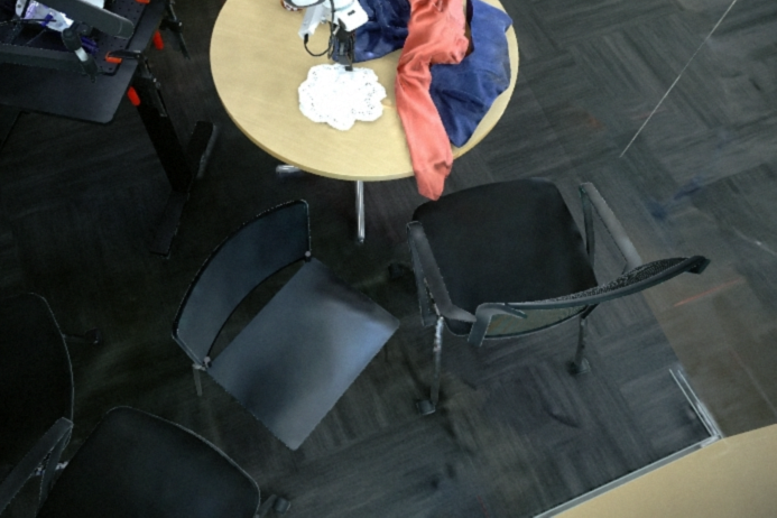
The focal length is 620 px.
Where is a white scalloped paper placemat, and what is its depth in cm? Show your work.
Position in the image: (347, 94)
Edge pixels: (298, 89), (381, 103)
Apparent span = √((381 − 298)² + (103 − 89)²) = 84 px
Actual span ≈ 23.8 cm
Depth = focal length × actual span ÷ apparent span = 620 × 23.8 ÷ 84 = 175.7 cm
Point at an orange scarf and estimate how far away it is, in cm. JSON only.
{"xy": [432, 15], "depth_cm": 179.0}
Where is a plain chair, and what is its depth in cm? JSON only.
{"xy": [310, 315], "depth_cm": 175.5}
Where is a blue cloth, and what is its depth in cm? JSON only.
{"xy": [450, 88], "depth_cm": 174.1}
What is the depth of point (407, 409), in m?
2.105
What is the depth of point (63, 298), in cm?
225.9
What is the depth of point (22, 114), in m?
2.607
